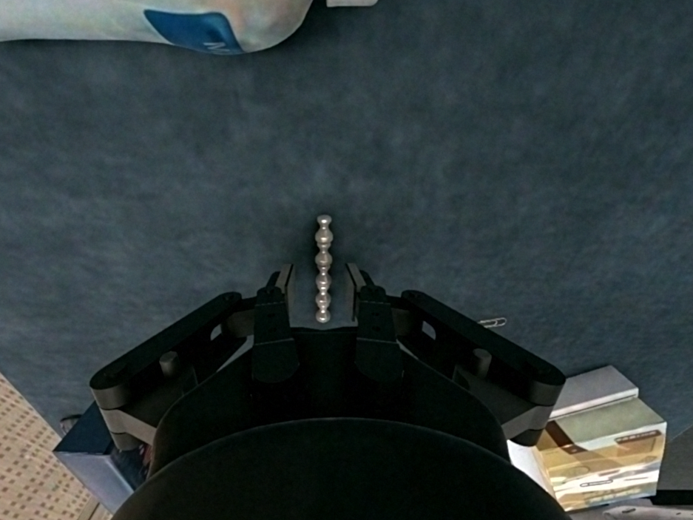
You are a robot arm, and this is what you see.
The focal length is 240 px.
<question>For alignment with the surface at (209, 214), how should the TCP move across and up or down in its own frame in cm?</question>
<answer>Just 6.9 cm left and 4.2 cm up.</answer>
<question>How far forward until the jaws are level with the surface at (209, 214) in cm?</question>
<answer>About 0.8 cm.</answer>
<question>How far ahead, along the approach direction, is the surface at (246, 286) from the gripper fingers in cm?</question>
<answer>1.6 cm in the pointing direction.</answer>
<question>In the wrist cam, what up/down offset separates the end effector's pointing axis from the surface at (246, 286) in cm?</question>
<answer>About 1.2 cm down.</answer>
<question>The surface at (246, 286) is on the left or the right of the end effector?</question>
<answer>Looks like left.</answer>
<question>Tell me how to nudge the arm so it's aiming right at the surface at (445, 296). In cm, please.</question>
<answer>9.6 cm right and 2.0 cm down in the tool frame.</answer>
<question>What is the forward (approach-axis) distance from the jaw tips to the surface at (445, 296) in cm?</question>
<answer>1.6 cm ahead.</answer>
